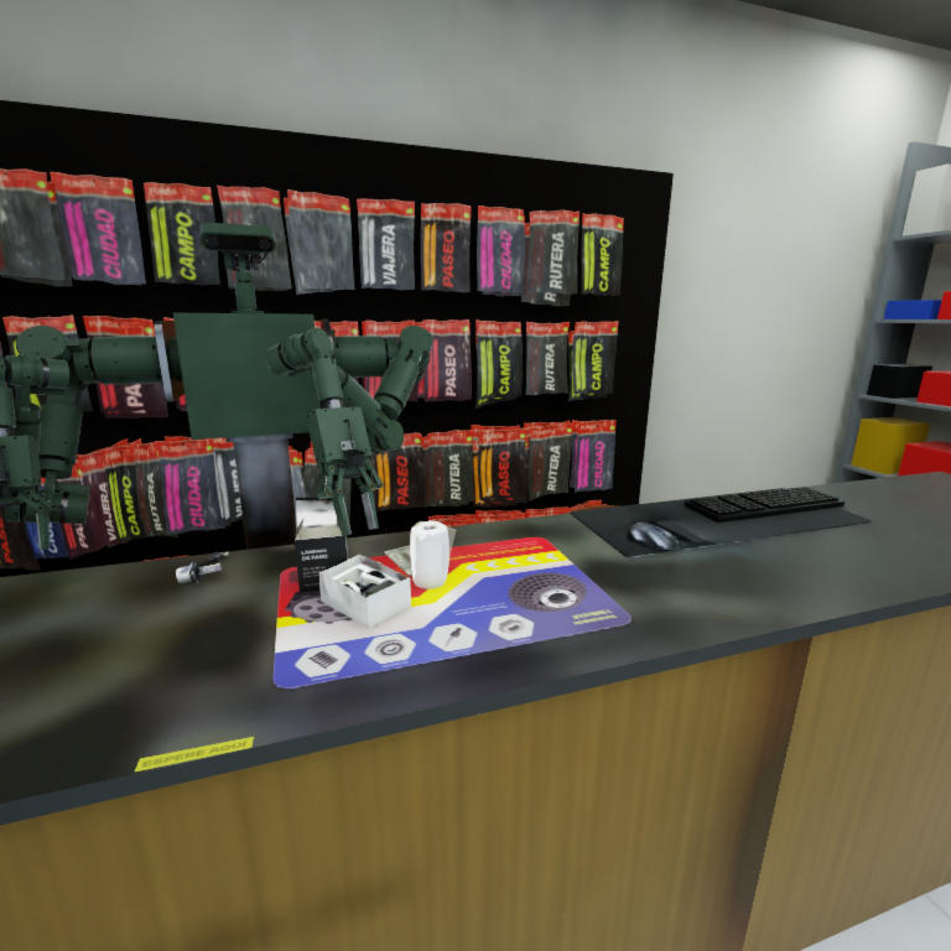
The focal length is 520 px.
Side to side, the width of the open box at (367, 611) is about 16.3cm.
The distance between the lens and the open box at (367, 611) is 87.2cm.
